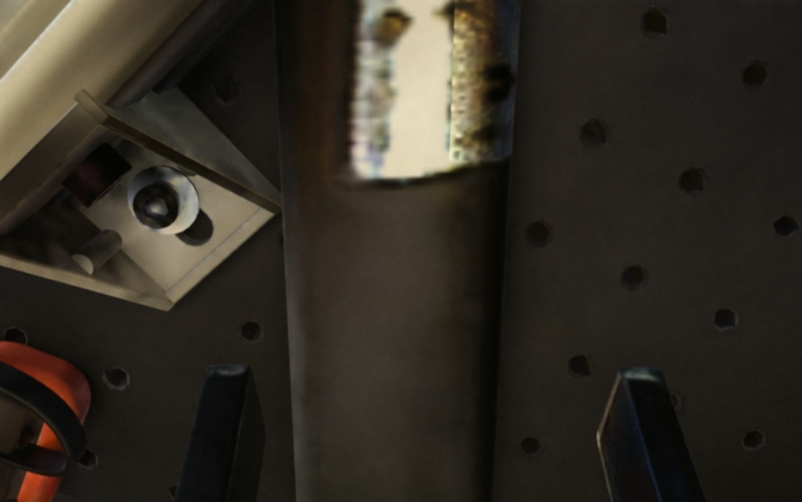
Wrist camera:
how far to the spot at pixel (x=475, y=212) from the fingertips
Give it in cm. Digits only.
3.1
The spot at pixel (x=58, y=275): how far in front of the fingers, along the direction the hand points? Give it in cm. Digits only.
1.8
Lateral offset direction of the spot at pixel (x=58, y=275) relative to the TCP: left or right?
left
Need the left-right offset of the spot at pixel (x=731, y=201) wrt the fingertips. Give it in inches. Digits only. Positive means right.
+2.7
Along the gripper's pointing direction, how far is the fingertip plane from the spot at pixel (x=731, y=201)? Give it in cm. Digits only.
4.7
